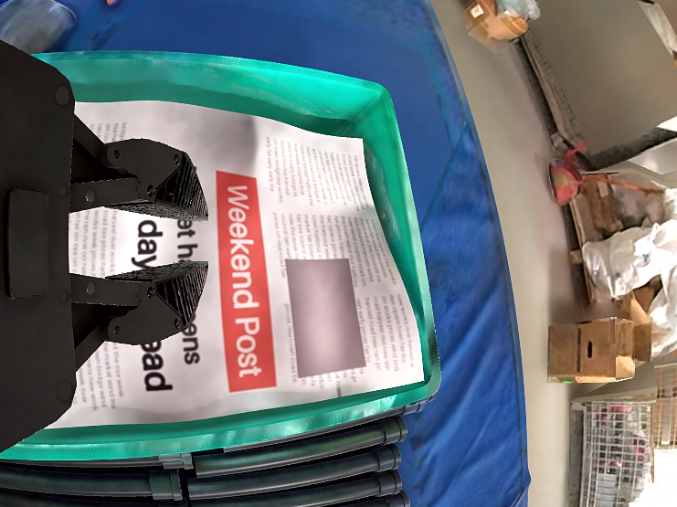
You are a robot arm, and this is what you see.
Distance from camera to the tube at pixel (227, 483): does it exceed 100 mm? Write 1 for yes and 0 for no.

1

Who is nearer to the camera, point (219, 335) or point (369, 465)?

It's point (219, 335).

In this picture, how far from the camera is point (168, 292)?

Close to 141 mm.

